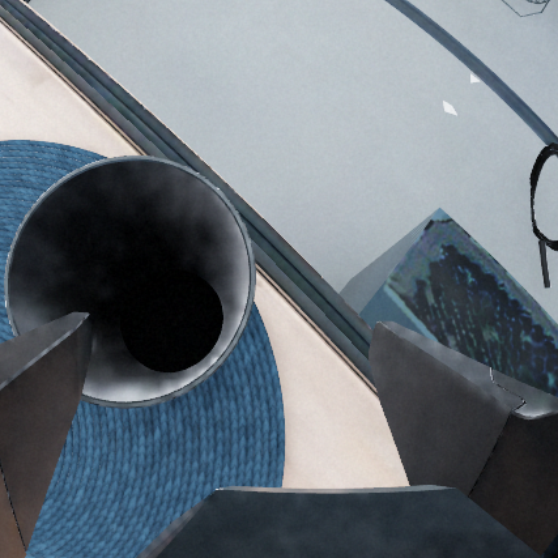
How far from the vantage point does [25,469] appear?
2.66 inches

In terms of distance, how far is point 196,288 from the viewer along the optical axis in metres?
0.255

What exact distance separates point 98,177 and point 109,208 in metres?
0.024

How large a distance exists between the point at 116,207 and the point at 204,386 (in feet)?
0.401

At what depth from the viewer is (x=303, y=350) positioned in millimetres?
264

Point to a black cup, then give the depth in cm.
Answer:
(183, 268), 25.0 cm

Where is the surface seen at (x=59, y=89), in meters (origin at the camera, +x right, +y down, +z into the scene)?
(-0.148, -0.133, 0.281)

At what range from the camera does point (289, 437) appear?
254 mm

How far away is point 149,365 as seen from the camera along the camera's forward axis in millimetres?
244

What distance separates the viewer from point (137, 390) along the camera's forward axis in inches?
6.08

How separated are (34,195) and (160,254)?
109 millimetres

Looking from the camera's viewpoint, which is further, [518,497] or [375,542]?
[518,497]

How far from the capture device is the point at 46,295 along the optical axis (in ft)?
0.499

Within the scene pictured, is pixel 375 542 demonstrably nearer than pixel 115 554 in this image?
Yes

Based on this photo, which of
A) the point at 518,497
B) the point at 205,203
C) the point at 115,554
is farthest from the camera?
the point at 115,554

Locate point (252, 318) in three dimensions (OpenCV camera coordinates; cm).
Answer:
(-1.4, 2.2, 26.1)

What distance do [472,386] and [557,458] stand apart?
2.2cm

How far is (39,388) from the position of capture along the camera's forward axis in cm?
7.3
